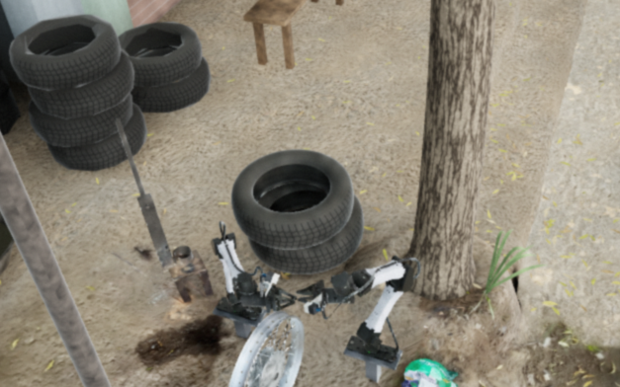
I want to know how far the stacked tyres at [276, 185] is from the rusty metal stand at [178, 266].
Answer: 0.67 m
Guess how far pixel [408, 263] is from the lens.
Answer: 3.27 m
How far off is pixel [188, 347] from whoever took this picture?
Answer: 3.24 m
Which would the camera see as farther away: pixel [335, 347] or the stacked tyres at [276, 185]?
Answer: the stacked tyres at [276, 185]
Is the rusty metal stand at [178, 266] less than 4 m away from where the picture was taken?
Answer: yes
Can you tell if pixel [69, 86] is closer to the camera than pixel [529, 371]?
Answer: no
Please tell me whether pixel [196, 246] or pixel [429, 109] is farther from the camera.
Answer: pixel [196, 246]
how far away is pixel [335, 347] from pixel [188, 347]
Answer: 0.67 m
